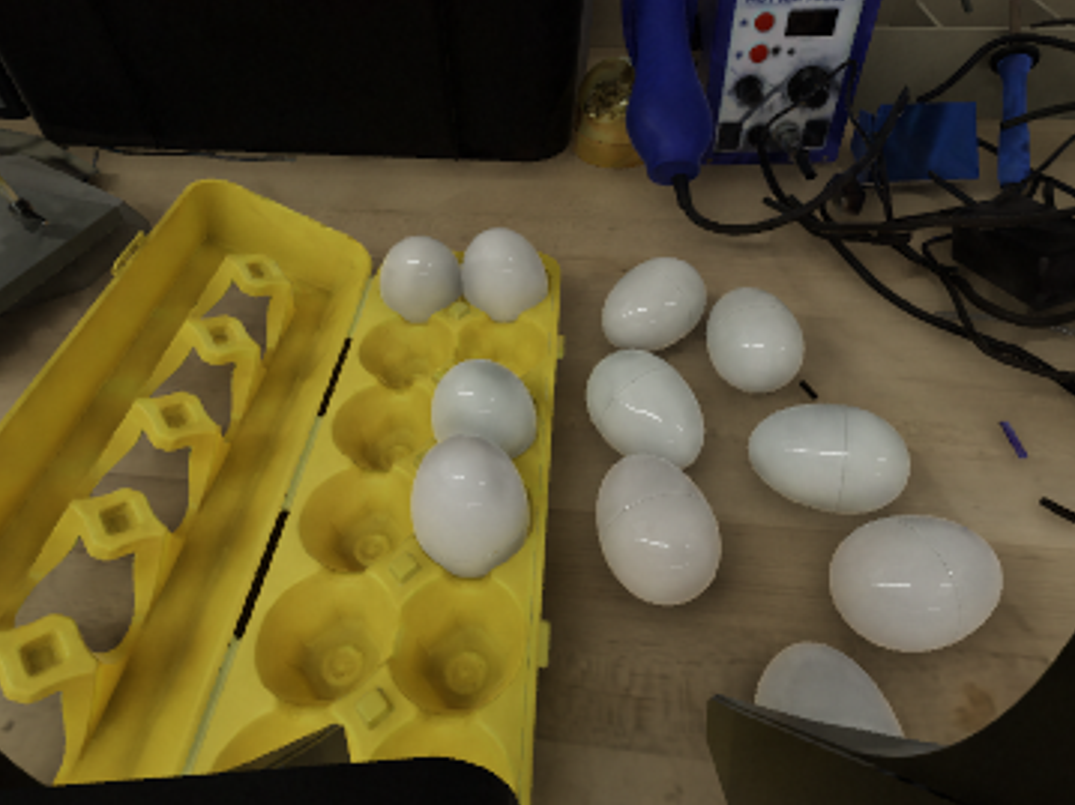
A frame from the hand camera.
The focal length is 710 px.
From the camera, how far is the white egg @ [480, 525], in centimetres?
25.0 cm.
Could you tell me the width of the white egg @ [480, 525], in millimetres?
44 mm.
